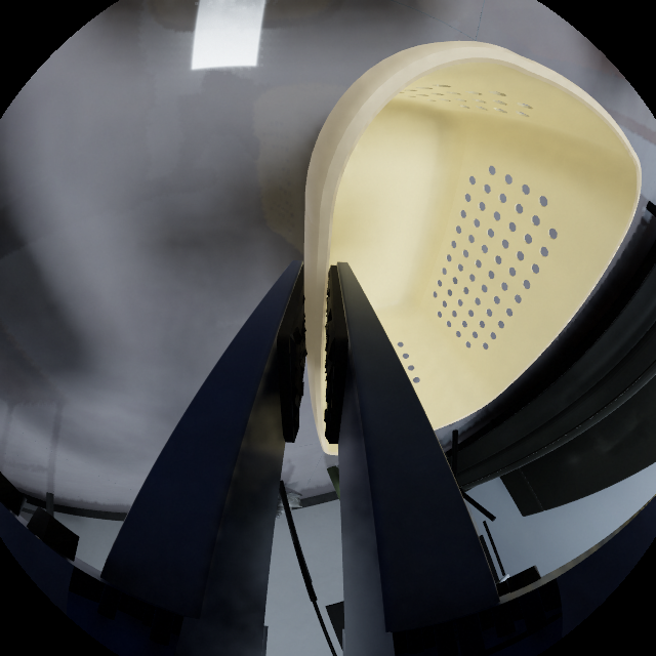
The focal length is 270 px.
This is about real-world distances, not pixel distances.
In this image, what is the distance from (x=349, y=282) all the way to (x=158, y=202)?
0.178 m

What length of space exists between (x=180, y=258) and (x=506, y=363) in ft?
0.868

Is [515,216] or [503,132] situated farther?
[515,216]

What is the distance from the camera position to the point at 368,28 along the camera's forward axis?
95 mm

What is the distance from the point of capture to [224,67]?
0.329 feet

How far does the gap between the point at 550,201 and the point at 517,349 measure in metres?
0.096

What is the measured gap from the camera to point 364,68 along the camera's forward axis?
0.120 metres

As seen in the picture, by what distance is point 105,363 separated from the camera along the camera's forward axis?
0.250m

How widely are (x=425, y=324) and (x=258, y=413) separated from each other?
0.222 meters

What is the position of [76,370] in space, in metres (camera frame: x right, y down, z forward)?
(-0.332, 0.056, 0.240)

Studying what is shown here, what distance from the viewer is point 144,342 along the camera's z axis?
0.249 meters

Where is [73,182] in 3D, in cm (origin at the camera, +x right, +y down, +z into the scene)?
(-18.7, -10.6, 11.1)

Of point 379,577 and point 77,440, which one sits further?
point 77,440

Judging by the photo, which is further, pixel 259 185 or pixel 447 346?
pixel 447 346

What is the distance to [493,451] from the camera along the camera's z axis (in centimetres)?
99.2

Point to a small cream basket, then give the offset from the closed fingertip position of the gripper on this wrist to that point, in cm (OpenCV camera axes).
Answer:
[413,137], offset (5.7, -10.9, 4.1)

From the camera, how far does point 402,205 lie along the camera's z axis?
17.1 cm

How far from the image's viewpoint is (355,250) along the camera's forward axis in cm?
19.4
